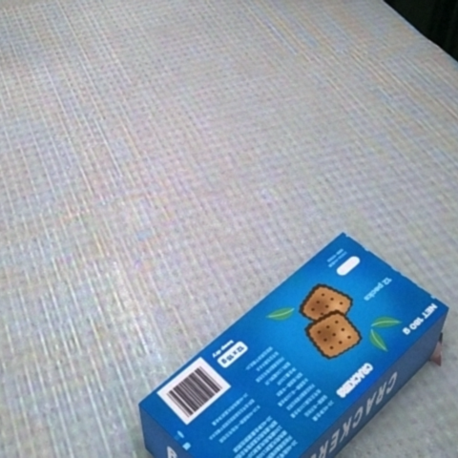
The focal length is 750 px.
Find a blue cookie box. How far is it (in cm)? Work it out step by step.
Location: (297, 399)
Opposite edges: (244, 314), (350, 440)
Span in pixels = sqrt((350 - 244)^2 + (440 - 314)^2) = 165 px
True span ≈ 10.9 cm
Depth = focal length * true span / span in pixels = 750 * 10.9 / 165 = 49.5 cm
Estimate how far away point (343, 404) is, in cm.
46.5
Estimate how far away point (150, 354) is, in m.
0.56
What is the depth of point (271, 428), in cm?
45.5
